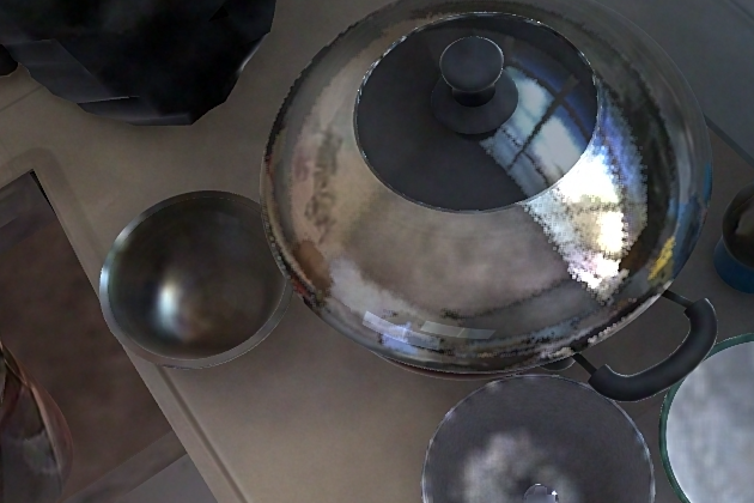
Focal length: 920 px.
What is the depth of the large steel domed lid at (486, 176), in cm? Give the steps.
Actual span ≈ 32.9 cm
Edge pixels: (260, 176), (713, 176)
Span in pixels = 713 − 260 = 453 px
Depth = focal length × actual span ÷ span in pixels = 920 × 32.9 ÷ 453 = 66.8 cm
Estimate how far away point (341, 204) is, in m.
0.637
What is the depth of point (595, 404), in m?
0.759
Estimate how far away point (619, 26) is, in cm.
68.1
